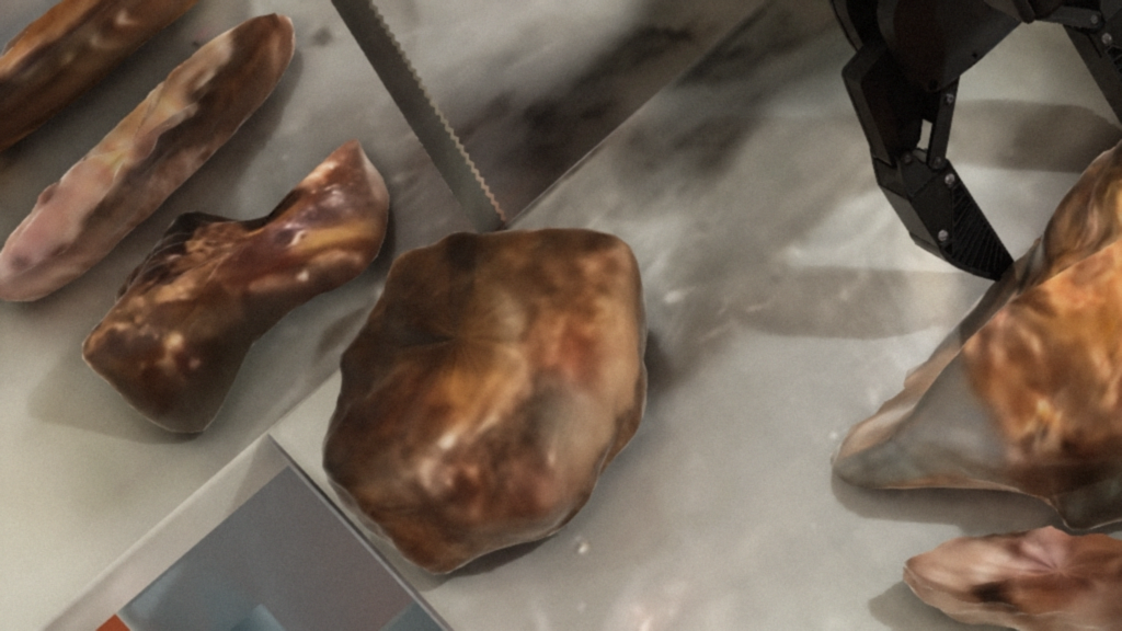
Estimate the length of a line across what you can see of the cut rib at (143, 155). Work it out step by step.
True span ≈ 4.2 cm
Edge pixels: (116, 126), (175, 190)
Apparent span = √((175 − 116)² + (190 − 126)²) = 87 px
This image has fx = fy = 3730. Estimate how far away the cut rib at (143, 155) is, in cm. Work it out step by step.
Depth = focal length × true span ÷ apparent span = 3730 × 4.2 ÷ 87 = 180.1 cm
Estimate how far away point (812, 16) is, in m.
1.720
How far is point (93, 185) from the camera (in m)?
1.779
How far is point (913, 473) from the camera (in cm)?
154.1
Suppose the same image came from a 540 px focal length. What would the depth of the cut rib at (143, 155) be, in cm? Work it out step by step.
Depth = focal length × true span ÷ apparent span = 540 × 4.2 ÷ 87 = 26.1 cm
